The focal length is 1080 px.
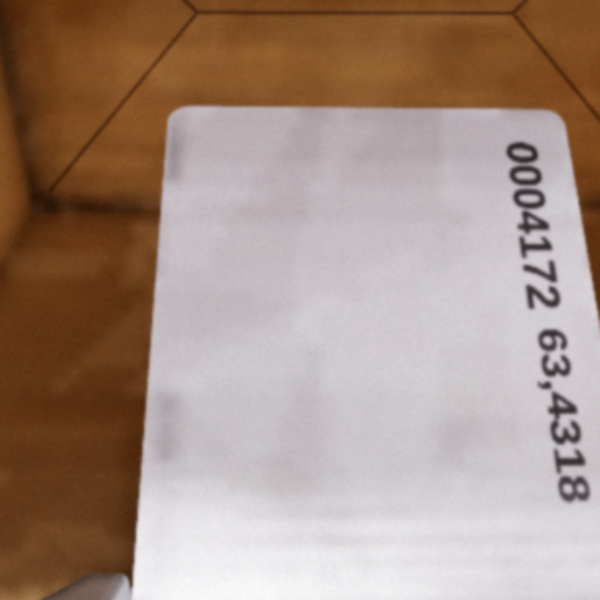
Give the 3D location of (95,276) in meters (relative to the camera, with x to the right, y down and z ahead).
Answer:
(-0.041, -0.004, 0.221)

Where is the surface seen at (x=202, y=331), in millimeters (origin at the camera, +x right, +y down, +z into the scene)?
(-12, 4, 129)

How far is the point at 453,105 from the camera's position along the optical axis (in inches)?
9.47

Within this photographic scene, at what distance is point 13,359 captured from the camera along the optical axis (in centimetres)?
18.9

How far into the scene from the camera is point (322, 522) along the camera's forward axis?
0.115 metres

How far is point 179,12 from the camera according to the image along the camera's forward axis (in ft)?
0.760

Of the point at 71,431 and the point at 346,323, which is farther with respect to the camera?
the point at 71,431

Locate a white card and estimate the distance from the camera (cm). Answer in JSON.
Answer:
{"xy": [361, 586], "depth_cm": 11.0}

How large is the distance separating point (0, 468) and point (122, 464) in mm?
18

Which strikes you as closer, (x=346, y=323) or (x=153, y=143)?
(x=346, y=323)

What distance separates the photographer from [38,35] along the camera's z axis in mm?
234

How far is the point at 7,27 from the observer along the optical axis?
0.233m

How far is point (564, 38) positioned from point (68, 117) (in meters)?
0.108

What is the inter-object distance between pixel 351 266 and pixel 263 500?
3.4 cm

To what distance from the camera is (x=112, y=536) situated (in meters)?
0.149

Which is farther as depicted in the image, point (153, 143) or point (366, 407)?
point (153, 143)

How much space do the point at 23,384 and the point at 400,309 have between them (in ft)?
0.259

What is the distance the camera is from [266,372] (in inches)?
4.94
